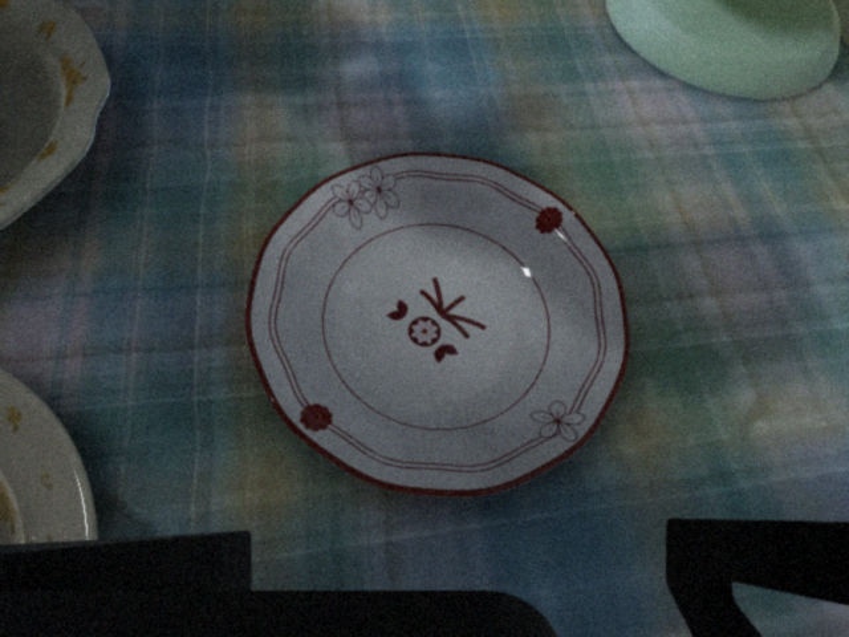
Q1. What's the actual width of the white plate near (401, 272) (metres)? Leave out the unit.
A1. 0.182

